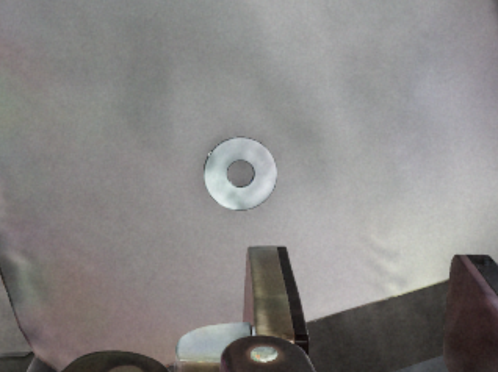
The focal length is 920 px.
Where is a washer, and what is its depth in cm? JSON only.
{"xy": [257, 161], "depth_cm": 23.5}
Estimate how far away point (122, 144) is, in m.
0.236
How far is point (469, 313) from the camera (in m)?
0.158
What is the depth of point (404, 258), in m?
0.242
